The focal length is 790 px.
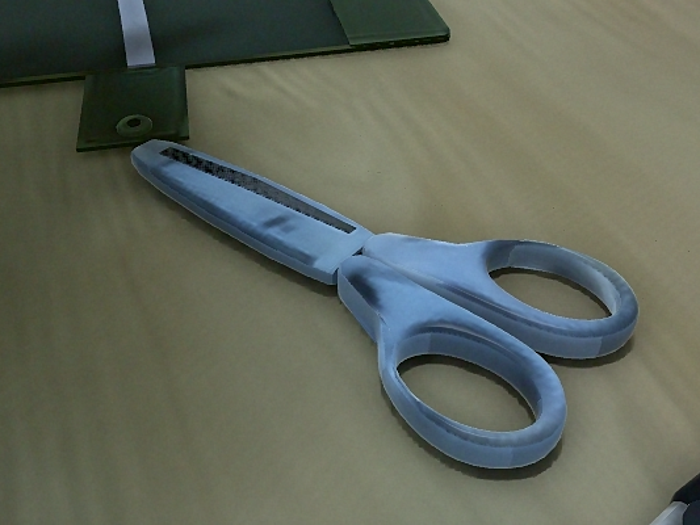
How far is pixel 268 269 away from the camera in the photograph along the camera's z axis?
0.188 m

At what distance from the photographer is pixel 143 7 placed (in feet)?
0.943

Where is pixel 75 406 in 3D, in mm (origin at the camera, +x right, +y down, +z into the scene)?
(-55, 29, 156)

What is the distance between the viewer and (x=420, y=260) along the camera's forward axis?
0.178 metres

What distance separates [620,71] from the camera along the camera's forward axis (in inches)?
10.50

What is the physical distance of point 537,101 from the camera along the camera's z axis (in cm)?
25.1

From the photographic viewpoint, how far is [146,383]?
161 millimetres

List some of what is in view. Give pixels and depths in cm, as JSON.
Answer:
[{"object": "light blue scissors", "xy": [459, 294], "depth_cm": 17.1}]

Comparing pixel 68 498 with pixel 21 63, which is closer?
pixel 68 498

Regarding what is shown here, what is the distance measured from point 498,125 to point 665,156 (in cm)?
4.8

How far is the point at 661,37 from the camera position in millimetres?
287

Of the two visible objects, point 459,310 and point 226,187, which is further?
point 226,187

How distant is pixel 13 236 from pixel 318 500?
0.354 feet

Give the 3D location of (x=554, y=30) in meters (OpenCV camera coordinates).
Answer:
(0.074, -0.084, 0.290)

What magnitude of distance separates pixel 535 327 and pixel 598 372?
0.053ft

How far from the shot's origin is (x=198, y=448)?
0.149 meters

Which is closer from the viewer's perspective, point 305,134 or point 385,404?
point 385,404

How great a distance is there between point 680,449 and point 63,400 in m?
0.120
